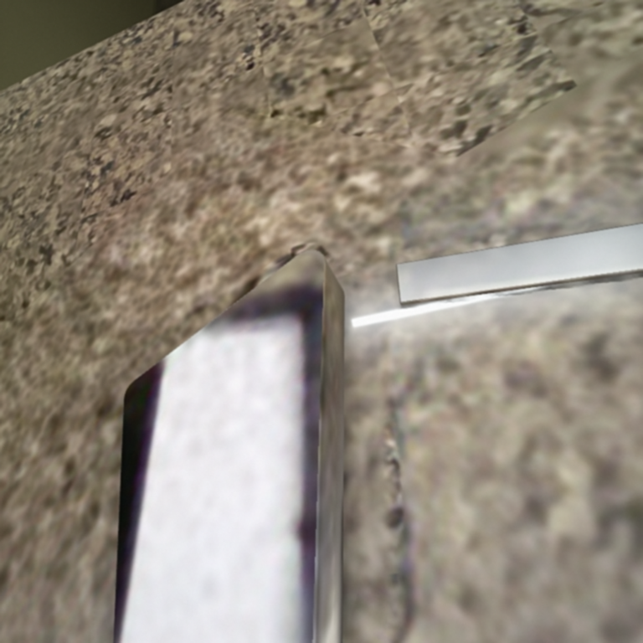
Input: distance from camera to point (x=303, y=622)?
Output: 7.5 cm
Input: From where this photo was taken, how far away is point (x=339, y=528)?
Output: 9.6 cm
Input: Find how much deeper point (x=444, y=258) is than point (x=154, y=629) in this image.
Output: 3.3 cm
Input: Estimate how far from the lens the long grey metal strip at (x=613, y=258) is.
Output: 10.1 cm
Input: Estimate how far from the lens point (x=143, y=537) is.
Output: 9.2 cm
